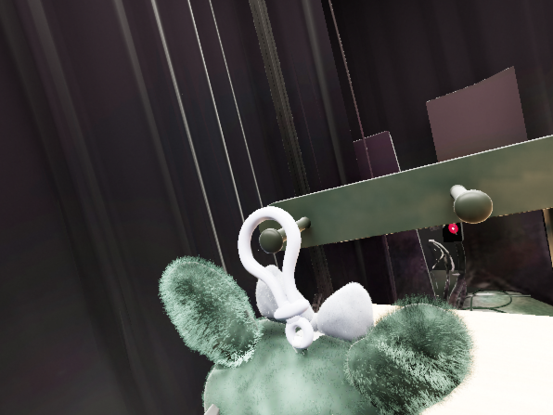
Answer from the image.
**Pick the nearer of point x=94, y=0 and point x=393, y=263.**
Point x=94, y=0.

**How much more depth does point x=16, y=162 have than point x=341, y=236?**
That's about 32.9 inches.

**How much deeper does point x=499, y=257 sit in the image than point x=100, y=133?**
Around 19.3 inches, I think.

